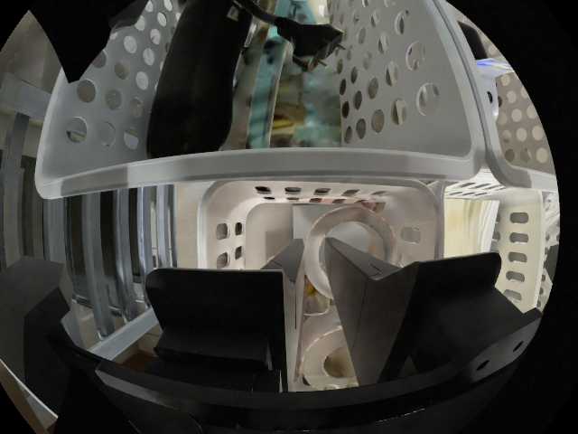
quick check: pixel (314, 65) or the teal strip at (268, 59) closer to cam?
A. the teal strip at (268, 59)
B. pixel (314, 65)
Answer:
B
quick check: the white perforated basket at (438, 158) or pixel (149, 25) closer to cam?
A. pixel (149, 25)
B. the white perforated basket at (438, 158)
Answer:
B
quick check: pixel (451, 45) or pixel (355, 188) closer to cam?
A. pixel (451, 45)
B. pixel (355, 188)
Answer:
A
quick check: pixel (425, 343) or pixel (432, 226) closer to cam?
A. pixel (432, 226)
B. pixel (425, 343)
Answer:
B
Not the pixel distance, the real one: how far is the teal strip at (268, 59) from the white perforated basket at (438, 158)?
A. 134mm
B. 94mm
C. 190mm
D. 271mm
Answer:
A
If I'm looking through this camera, how far away is pixel (200, 120)?
A. 176mm
B. 124mm
Answer:
B
How far would I have to move to get from pixel (425, 343) to pixel (149, 25) in a straight line?
A. 776mm
B. 231mm
C. 1423mm
D. 424mm
Answer:
B
Not the pixel distance, the real one: how far is pixel (200, 120) from pixel (314, 65)?
A. 76mm
B. 37mm
Answer:
A
